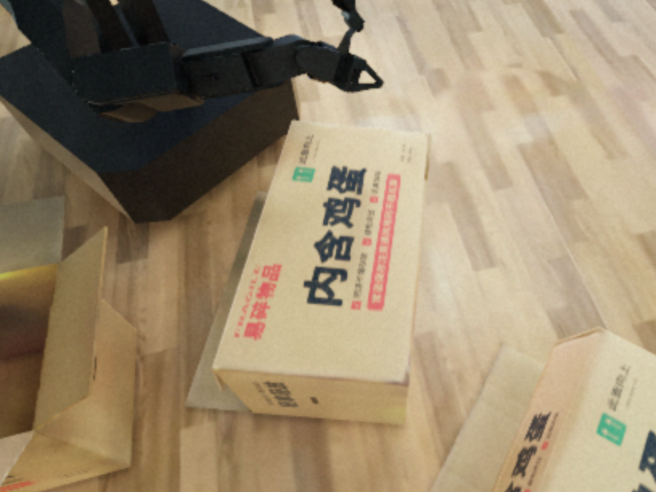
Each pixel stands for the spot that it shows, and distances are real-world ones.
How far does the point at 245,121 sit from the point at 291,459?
34.12 inches

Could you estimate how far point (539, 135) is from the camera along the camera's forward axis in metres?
1.517

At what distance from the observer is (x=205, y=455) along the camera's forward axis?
3.775 ft

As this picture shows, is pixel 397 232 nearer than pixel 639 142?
Yes

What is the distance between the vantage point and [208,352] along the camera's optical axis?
126.6 centimetres

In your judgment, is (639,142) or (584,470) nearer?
(584,470)

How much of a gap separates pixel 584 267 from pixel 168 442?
3.590ft

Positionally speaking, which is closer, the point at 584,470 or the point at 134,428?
the point at 584,470

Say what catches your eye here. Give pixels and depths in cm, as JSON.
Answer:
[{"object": "brown cardboard box", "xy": [346, 274], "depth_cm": 98.4}]

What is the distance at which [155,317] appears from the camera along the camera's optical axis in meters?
1.337

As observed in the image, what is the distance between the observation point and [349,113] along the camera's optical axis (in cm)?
164.9

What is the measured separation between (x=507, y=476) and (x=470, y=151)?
0.981 metres

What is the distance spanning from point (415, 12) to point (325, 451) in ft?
5.427

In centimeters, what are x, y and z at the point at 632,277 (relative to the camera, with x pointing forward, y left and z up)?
(121.8, -84.5, -8.9)

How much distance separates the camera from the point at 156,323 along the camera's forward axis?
4.354ft

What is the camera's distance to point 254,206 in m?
1.479

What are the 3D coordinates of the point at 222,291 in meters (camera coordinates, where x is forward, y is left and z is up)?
(1.352, 0.246, -0.111)

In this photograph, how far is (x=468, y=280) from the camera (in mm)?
1278
